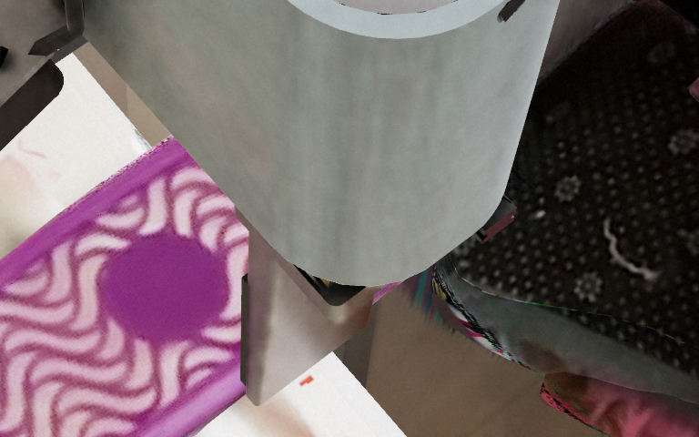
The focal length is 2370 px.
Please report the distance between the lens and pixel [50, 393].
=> Approximately 52.5 centimetres
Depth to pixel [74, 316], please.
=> Approximately 53.5 centimetres
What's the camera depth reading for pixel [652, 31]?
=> Approximately 79.1 centimetres
